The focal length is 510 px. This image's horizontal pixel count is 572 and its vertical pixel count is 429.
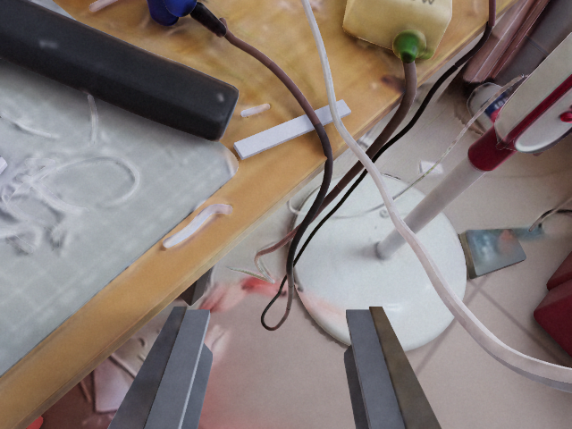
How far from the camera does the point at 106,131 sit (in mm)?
224

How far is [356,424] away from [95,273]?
0.115 metres

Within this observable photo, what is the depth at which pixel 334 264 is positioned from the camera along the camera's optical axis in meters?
0.990

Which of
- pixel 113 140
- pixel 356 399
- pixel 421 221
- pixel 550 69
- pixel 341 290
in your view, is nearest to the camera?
pixel 356 399

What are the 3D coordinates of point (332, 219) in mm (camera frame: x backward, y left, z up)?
(-1034, -96, -10)

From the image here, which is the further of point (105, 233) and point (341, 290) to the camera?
point (341, 290)

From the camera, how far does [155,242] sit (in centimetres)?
20.7

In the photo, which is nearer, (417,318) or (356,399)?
(356,399)

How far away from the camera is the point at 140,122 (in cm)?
23.0

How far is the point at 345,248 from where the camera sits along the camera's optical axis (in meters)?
1.008

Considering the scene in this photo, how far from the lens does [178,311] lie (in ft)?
0.524

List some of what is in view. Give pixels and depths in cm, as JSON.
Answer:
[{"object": "blue hot glue gun", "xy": [164, 11], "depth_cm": 25.3}, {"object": "grey cutting mat", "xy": [54, 278], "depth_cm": 19.2}, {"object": "dark power cable", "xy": [303, 105], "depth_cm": 25.0}, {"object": "small white strip", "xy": [295, 129], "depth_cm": 24.8}]

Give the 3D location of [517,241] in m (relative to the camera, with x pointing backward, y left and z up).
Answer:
(-1.137, -0.519, -0.061)

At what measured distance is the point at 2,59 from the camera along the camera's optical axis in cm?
22.7

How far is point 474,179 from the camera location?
0.733 meters

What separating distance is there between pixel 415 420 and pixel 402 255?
3.071ft

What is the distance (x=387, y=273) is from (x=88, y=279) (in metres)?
0.858

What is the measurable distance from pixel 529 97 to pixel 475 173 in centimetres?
16.1
